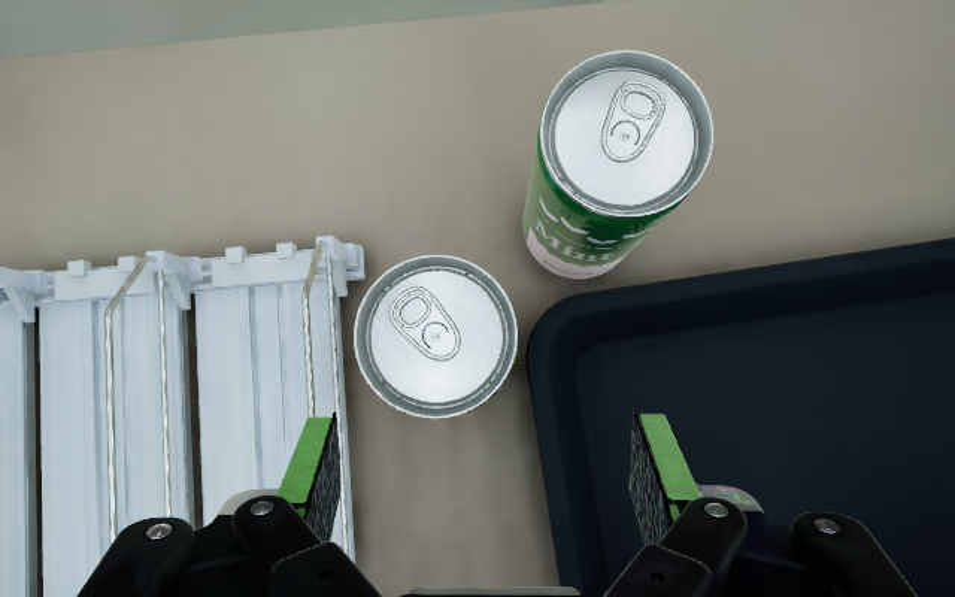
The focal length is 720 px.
Query: From the wrist camera view, how far is the green soda can at x=594, y=160 from the fingertips, in inches? A rough figure will do.
Result: roughly 3 inches
Query: From where the fingers are now, what move reaches the spot at pixel x=497, y=267? Give all three directions. Measure in inches. A rough figure will do.
Result: Should be 0 inches to the right, 0 inches up and 6 inches forward.
Query: Tell me whether the jaws would still fall short of the spot at pixel x=711, y=145 once pushed 2.5 inches along their axis. Write 1 for yes and 0 for no.
Result: 0
Query: Compute the x-y correction (tool frame, no approach) needed to point the gripper at the spot at pixel x=711, y=145. Measure in inches. A rough figure will do.
Result: Shift 3 inches to the right and 3 inches up.
